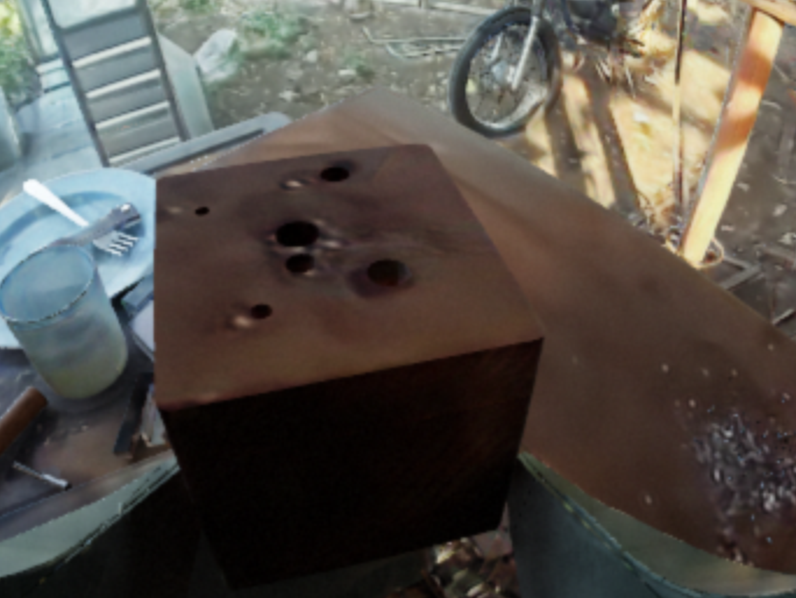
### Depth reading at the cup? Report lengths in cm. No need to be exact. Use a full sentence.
The distance from the camera to the cup is 45 cm.

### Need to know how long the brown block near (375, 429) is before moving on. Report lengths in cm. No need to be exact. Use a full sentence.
The span of the brown block near (375, 429) along its longest direction is 9 cm.

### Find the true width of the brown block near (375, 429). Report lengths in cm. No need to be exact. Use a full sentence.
The width of the brown block near (375, 429) is 6 cm.

